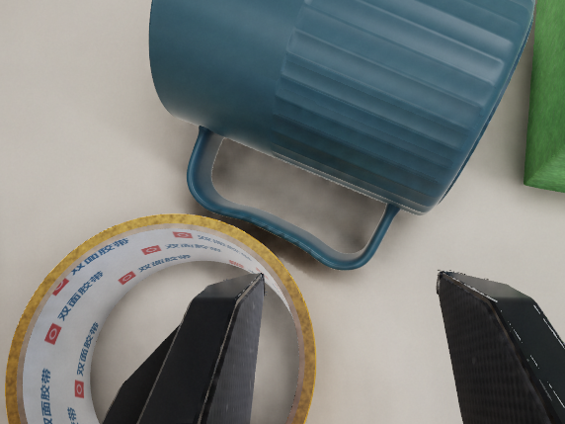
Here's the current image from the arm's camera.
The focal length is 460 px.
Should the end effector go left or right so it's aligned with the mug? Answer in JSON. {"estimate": "left"}
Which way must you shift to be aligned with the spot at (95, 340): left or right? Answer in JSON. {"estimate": "left"}
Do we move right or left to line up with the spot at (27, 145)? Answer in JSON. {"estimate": "left"}
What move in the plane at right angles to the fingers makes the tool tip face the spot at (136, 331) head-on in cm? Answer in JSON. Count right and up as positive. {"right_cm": -7.3, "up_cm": -5.3}
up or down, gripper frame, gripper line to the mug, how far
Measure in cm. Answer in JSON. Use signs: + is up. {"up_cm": 4.1}
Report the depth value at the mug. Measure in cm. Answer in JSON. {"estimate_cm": 12.5}
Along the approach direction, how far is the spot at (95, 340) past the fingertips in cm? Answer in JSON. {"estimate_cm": 4.4}
